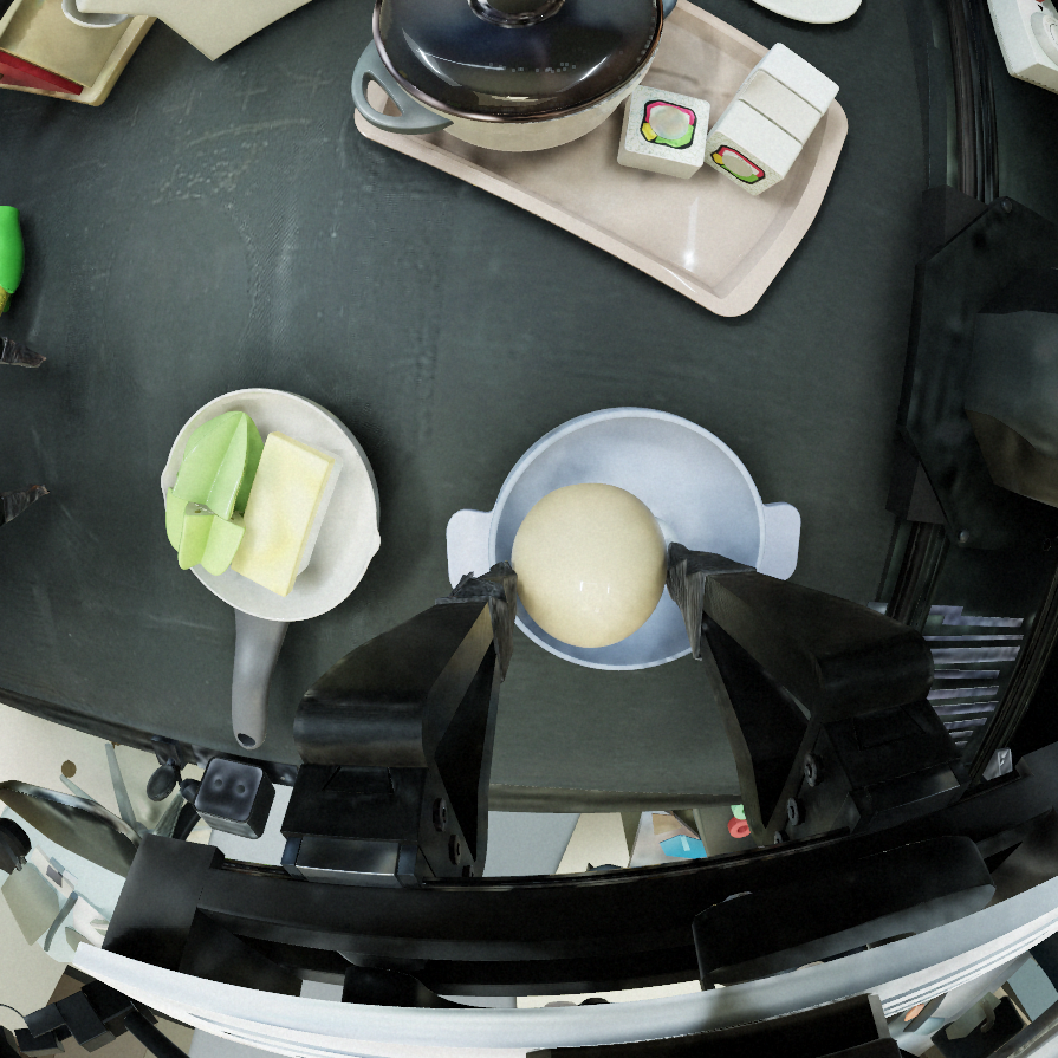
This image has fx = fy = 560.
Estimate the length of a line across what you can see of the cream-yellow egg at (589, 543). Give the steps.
Real span ~ 4.2 cm
Edges: (589, 483), (589, 647)
Apparent span = 647 - 483 = 164 px
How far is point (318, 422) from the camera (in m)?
0.254
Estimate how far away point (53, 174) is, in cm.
19.2
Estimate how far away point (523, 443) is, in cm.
27.2
